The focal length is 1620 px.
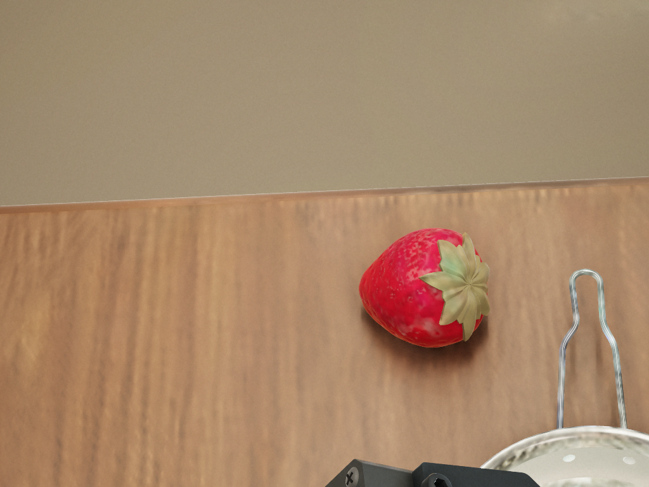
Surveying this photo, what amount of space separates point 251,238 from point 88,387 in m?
0.085

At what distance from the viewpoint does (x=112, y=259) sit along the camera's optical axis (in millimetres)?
597

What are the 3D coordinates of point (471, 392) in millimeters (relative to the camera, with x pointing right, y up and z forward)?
(50, -50, 549)

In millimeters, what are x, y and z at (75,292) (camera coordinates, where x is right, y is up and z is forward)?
(-90, -18, 587)

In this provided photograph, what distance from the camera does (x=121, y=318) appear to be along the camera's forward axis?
1.897 feet

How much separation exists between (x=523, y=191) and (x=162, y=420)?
6.41 inches

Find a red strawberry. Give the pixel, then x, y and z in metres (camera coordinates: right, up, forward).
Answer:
(409,288), at (0.028, -0.015, 0.535)

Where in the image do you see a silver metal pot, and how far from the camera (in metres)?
(554, 465), 0.510 metres

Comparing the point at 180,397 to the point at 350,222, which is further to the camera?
the point at 350,222

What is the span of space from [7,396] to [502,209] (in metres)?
0.192

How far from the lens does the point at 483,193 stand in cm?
60.8

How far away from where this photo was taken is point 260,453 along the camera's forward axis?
538mm

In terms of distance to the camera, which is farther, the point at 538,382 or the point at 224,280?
the point at 224,280

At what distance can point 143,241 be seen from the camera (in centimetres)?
60.2

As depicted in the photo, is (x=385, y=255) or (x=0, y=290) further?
(x=0, y=290)

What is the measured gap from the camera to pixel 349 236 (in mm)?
598

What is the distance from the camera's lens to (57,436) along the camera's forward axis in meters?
0.546

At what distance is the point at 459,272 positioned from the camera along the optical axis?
538 millimetres

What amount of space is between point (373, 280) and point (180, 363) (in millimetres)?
74
